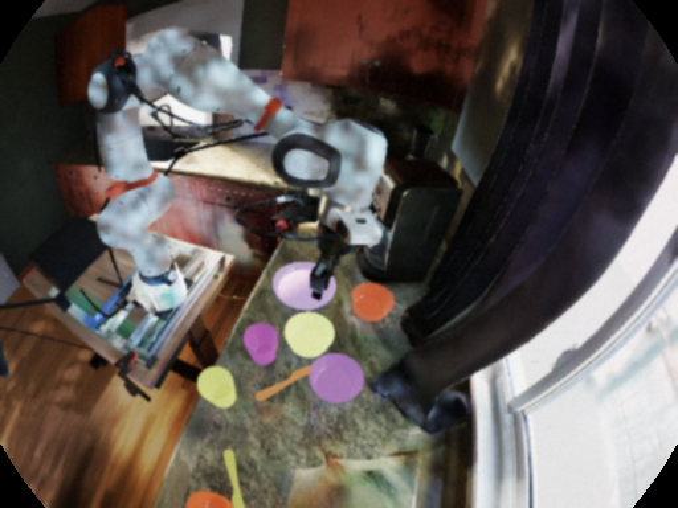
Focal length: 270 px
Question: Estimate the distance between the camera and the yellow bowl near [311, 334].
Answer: ~664 mm

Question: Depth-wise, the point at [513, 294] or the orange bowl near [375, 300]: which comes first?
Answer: the point at [513, 294]

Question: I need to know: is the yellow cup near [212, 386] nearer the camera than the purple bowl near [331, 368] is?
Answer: yes

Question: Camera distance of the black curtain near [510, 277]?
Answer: ~402 mm

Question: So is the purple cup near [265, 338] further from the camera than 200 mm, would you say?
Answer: yes

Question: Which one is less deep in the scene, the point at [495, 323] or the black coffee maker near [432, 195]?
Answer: the point at [495, 323]

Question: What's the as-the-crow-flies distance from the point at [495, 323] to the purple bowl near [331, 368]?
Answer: ~384 mm

